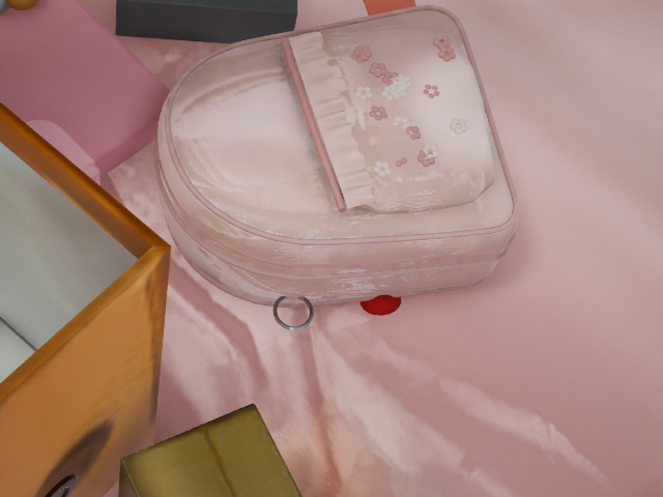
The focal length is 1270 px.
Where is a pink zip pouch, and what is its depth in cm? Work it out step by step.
Position in the image: (384, 123)
Opposite edges: (166, 225), (493, 119)
Size in pixels = sqrt((493 - 166)^2 + (225 - 119)^2) = 344 px
Physical size ≈ 11.1 cm
Distance = focal length * physical size / size in pixels = 1270 * 11.1 / 344 = 41.0 cm
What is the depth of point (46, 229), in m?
0.329
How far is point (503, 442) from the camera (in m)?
0.411
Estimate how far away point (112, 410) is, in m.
0.334
